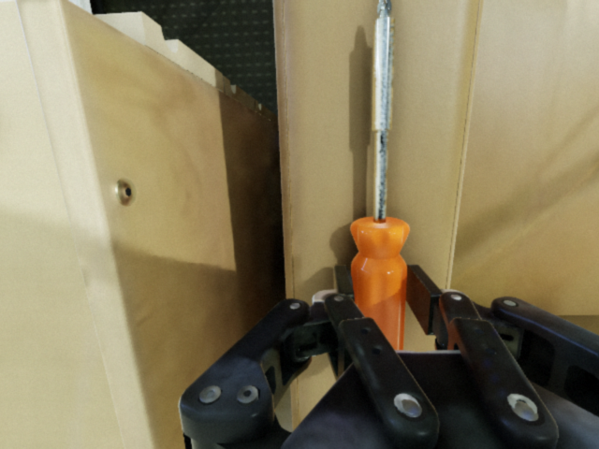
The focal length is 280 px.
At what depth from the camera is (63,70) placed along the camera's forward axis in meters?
0.122

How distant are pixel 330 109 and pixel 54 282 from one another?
17.0 centimetres

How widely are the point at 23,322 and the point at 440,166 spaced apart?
0.794 ft

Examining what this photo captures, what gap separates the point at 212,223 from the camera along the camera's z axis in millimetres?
263

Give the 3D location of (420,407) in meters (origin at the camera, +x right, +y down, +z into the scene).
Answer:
(0.027, 0.040, 0.061)

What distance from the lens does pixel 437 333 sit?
0.120 m

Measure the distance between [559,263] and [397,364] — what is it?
46.9 cm

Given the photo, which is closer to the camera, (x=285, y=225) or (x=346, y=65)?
(x=346, y=65)

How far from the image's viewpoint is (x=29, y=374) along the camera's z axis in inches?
6.64

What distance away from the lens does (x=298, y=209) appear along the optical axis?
0.167m

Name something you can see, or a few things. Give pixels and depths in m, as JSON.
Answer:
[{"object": "orange screwdriver", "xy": [387, 296], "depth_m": 0.142}]

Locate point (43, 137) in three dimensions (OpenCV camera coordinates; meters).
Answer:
(-0.115, -0.039, 0.133)

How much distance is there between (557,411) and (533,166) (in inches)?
15.75

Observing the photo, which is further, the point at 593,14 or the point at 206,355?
the point at 593,14

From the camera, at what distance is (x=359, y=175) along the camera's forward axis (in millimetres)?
157

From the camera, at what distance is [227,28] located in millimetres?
759

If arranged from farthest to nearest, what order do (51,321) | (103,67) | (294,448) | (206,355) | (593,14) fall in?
(593,14), (206,355), (51,321), (103,67), (294,448)

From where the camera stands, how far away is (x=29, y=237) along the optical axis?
0.146 meters
